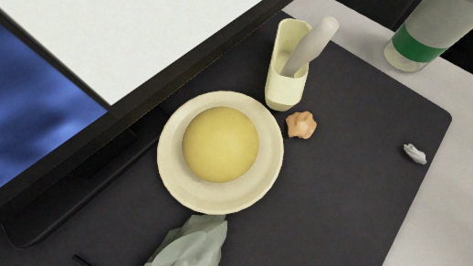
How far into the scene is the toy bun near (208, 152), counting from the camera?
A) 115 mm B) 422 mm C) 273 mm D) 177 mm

D)

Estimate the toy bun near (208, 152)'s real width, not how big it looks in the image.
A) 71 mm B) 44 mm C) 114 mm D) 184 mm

A)

